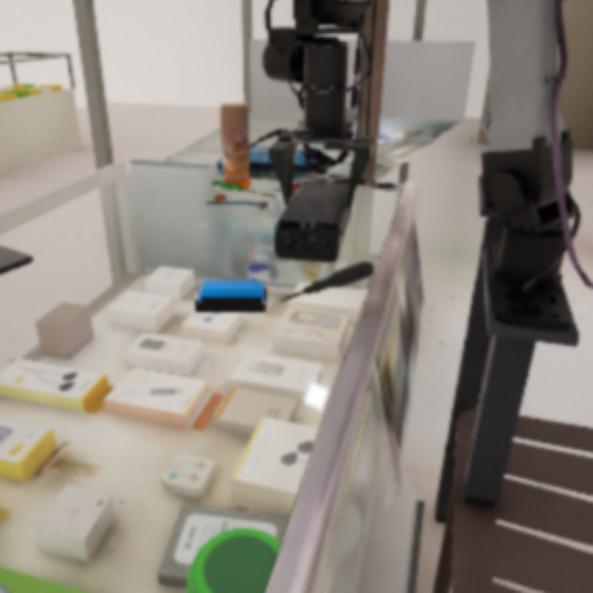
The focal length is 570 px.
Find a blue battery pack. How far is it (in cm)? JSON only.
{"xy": [246, 290], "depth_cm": 61.4}
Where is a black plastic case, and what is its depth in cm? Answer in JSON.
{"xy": [317, 198], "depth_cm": 80.3}
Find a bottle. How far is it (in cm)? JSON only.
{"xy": [238, 169], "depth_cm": 102.4}
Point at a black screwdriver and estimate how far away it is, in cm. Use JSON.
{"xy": [352, 275], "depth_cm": 66.4}
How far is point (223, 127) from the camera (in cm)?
99.7
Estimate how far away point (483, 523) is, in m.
0.73
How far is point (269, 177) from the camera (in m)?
1.09
